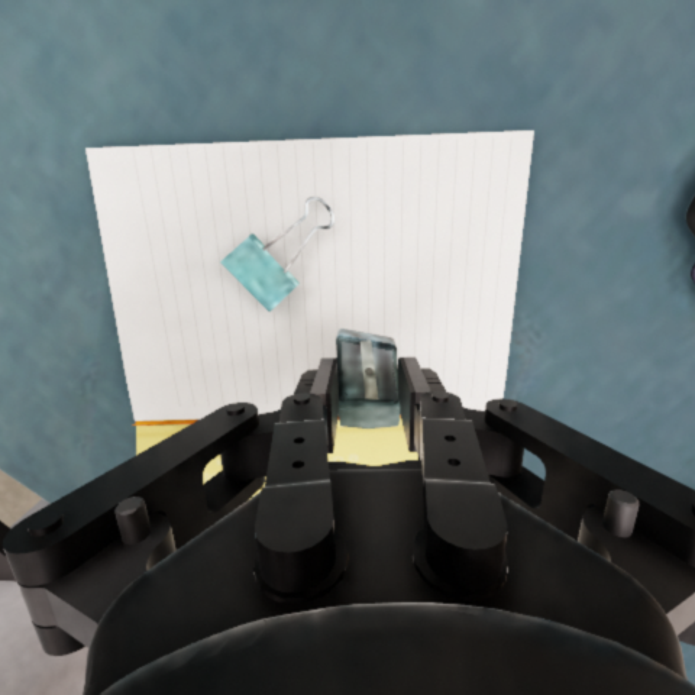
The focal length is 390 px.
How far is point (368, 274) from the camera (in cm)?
19.2
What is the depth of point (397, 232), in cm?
18.6
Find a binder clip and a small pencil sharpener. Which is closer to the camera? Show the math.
Binder clip: at (264, 277), depth ≈ 18.2 cm
Small pencil sharpener: at (374, 355), depth ≈ 14.8 cm
Compare the depths: 14.8 < 18.2
Closer: small pencil sharpener
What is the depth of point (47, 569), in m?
0.066
